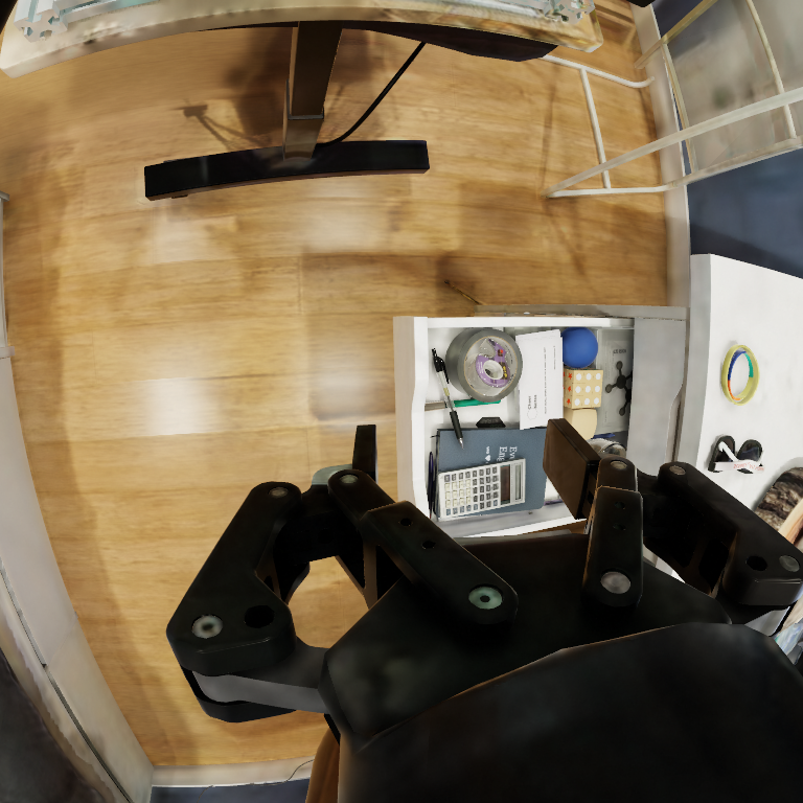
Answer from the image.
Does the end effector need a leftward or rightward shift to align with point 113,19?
It's left for point 113,19.
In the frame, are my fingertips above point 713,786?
Yes.
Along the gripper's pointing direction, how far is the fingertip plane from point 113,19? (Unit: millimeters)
I'd say 204 millimeters.
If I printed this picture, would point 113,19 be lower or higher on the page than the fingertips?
In the picture, point 113,19 appears higher than the fingertips.
